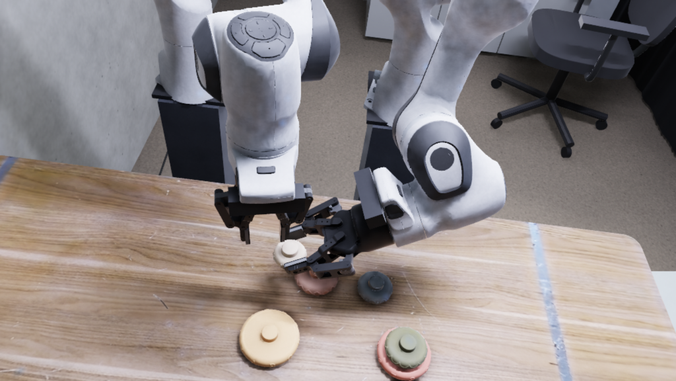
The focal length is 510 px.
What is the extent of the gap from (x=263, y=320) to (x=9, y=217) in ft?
1.658

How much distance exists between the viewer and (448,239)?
0.976 metres

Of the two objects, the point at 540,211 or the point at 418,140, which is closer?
the point at 418,140

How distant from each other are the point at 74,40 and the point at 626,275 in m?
1.651

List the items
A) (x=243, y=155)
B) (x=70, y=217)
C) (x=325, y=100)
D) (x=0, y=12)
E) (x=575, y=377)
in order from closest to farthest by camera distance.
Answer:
(x=243, y=155)
(x=575, y=377)
(x=70, y=217)
(x=0, y=12)
(x=325, y=100)

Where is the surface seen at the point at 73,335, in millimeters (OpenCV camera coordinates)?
(-405, 221, 775)

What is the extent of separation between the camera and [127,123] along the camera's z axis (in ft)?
6.810

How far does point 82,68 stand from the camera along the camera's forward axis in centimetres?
167.3

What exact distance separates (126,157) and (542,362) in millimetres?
1810

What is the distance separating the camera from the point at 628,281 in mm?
952

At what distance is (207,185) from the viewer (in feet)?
3.302

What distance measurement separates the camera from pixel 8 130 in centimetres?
133.4

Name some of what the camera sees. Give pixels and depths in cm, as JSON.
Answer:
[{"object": "blue grey ring", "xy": [376, 285], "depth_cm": 85.8}, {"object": "yellow orange ring", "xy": [270, 346], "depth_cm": 77.5}, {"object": "green ring", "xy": [408, 352], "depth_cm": 77.1}]

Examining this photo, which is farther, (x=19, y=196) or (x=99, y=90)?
(x=99, y=90)

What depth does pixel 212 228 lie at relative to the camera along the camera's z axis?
0.937 m

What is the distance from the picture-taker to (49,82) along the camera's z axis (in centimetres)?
149.6

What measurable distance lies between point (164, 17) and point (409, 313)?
756mm

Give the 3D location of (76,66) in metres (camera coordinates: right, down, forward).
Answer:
(-0.842, -0.399, 1.635)
